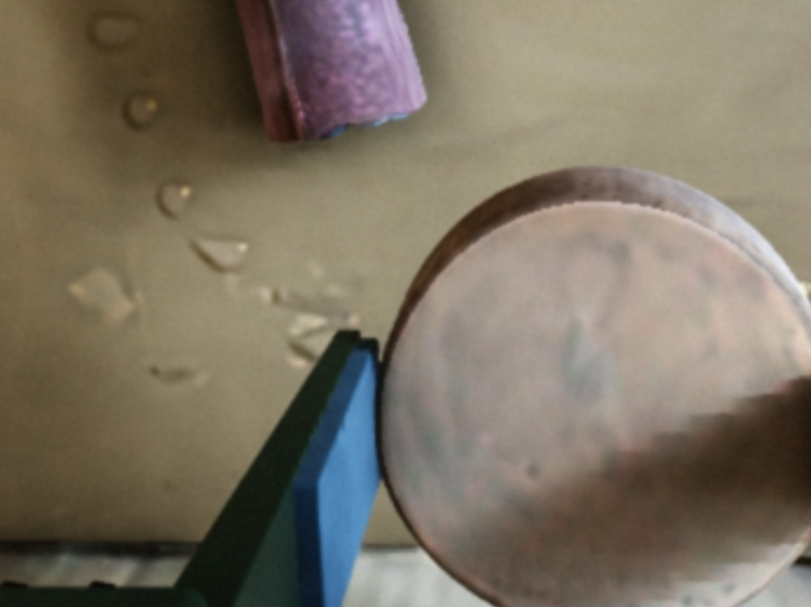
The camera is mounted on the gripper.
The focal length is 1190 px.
the wooden disc at (570, 423) width across: 74 millimeters.
